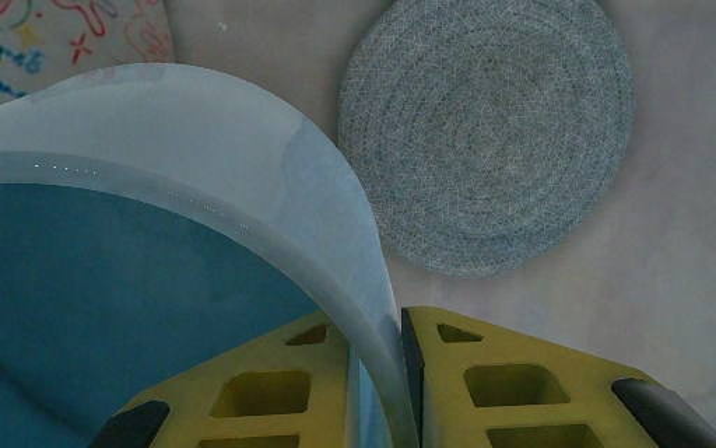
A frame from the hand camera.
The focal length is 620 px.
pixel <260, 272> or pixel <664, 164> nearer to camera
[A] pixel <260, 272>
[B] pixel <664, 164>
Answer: [A]
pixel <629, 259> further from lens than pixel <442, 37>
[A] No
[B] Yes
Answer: [B]
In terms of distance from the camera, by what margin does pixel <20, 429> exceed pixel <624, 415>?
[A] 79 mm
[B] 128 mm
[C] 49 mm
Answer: [A]
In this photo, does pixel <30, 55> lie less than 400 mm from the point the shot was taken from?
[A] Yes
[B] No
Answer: [A]
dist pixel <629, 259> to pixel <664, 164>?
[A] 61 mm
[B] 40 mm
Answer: [B]
